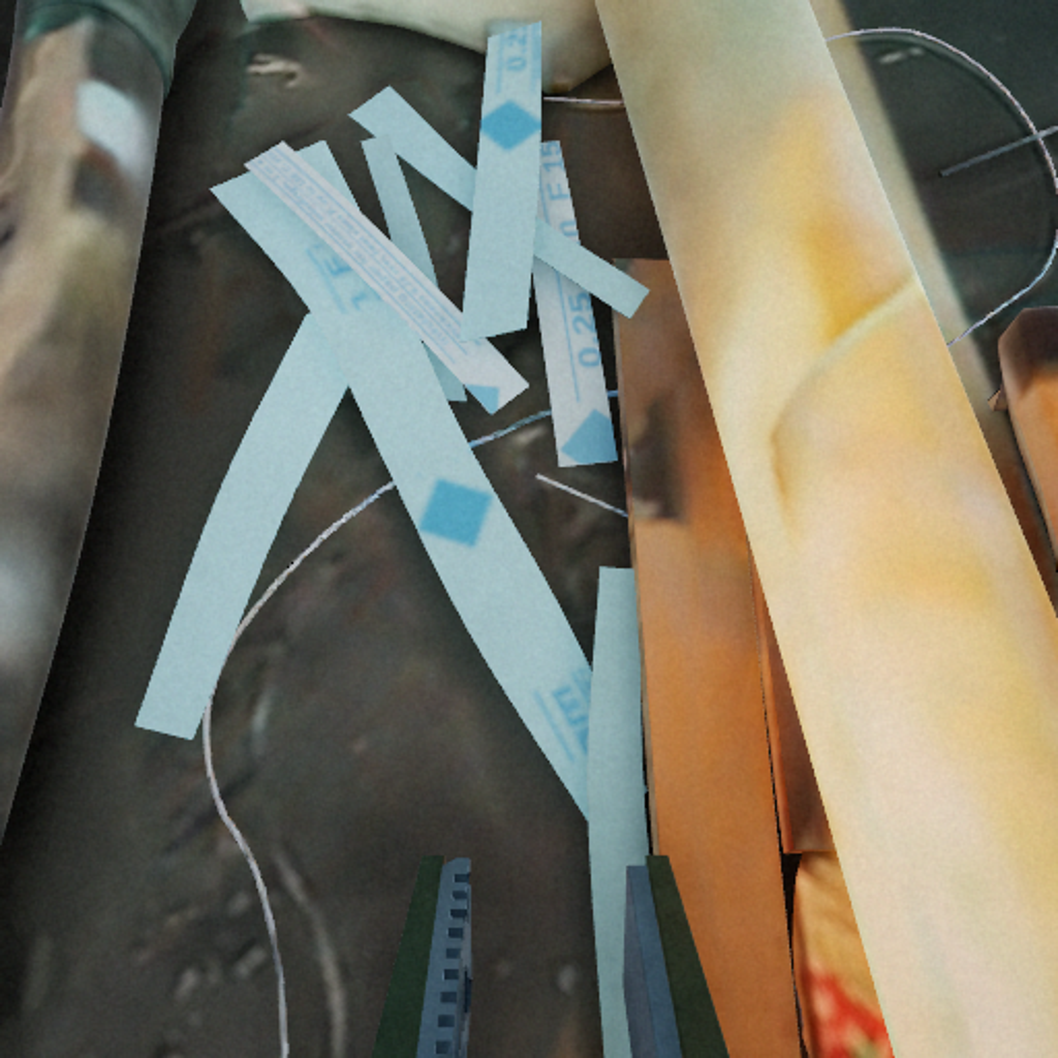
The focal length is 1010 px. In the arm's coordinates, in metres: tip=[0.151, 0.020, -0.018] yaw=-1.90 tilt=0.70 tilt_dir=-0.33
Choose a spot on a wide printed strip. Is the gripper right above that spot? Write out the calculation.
Wide printed strip: pixel (375, 339)
Where the gripper would land: (542, 930)
Offset right in the image ~ -0.038 m
Offset up in the image ~ 0.127 m
Image right, in the arm's axes = (cos(yaw), sin(yaw)) = (cos(-1.90), sin(-1.90)) = (-0.323, -0.946)
Image up, in the arm's axes = (-sin(yaw), cos(yaw)) = (0.946, -0.323)
Move = offset right * image right + offset up * image up = -0.038 * (-0.323, -0.946) + 0.127 * (0.946, -0.323) = (0.132, -0.005) m
Target = tip + move = (0.151, 0.020) + (0.132, -0.005) = (0.283, 0.015) m
Length of the move = sqrt(0.132**2 + (-0.005)**2) = 0.132 m
Lined up (within 0.02 m)? 0.132 >= 0.02, so no
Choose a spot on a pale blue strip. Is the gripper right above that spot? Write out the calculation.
Pale blue strip: pixel (302, 393)
Where the gripper would land: (542, 930)
Offset right in the image ~ -0.055 m
Offset up in the image ~ 0.113 m
Image right, in the arm's axes = (cos(yaw), sin(yaw)) = (cos(-1.90), sin(-1.90)) = (-0.323, -0.946)
Image up, in the arm's axes = (-sin(yaw), cos(yaw)) = (0.946, -0.323)
Move = offset right * image right + offset up * image up = -0.055 * (-0.323, -0.946) + 0.113 * (0.946, -0.323) = (0.125, 0.016) m
Target = tip + move = (0.151, 0.020) + (0.125, 0.016) = (0.276, 0.036) m
Length of the move = sqrt(0.125**2 + 0.016**2) = 0.126 m
Lined up (within 0.02 m)? 0.126 >= 0.02, so no
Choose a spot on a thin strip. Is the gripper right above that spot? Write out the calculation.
Thin strip: pixel (424, 137)
Where the gripper would land: (542, 930)
Offset right in the image ~ -0.030 m
Offset up in the image ~ 0.189 m
Image right, in the arm's axes = (cos(yaw), sin(yaw)) = (cos(-1.90), sin(-1.90)) = (-0.323, -0.946)
Image up, in the arm's axes = (-sin(yaw), cos(yaw)) = (0.946, -0.323)
Move = offset right * image right + offset up * image up = -0.030 * (-0.323, -0.946) + 0.189 * (0.946, -0.323) = (0.188, -0.033) m
Target = tip + move = (0.151, 0.020) + (0.188, -0.033) = (0.339, -0.013) m
Length of the move = sqrt(0.188**2 + (-0.033)**2) = 0.191 m
Lined up (within 0.02 m)? 0.191 >= 0.02, so no
